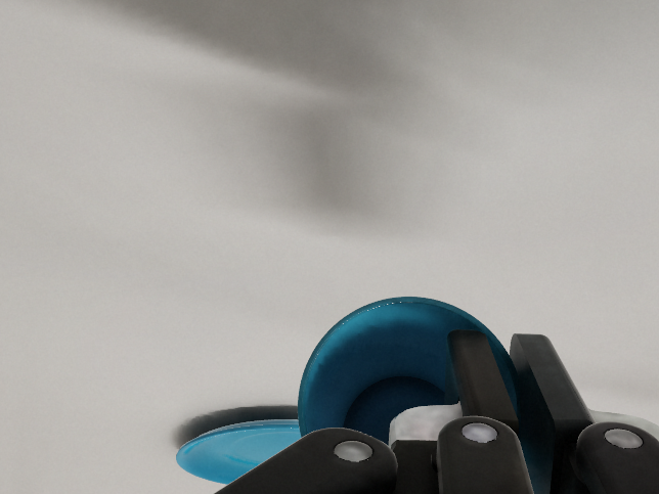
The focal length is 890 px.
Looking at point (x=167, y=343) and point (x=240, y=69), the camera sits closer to point (x=240, y=69).
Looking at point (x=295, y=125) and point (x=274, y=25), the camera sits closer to point (x=274, y=25).
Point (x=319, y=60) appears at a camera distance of 7.3in.
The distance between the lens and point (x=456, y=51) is 7.2in.
